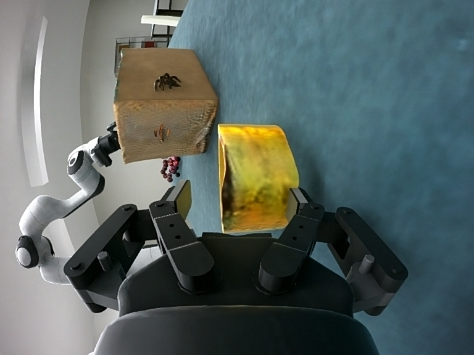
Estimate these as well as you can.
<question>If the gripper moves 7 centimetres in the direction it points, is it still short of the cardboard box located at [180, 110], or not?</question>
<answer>yes</answer>
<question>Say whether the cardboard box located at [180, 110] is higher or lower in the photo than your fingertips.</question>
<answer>higher</answer>
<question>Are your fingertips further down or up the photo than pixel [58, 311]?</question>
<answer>up</answer>
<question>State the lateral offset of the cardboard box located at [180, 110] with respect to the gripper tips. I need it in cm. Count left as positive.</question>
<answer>8.3</answer>
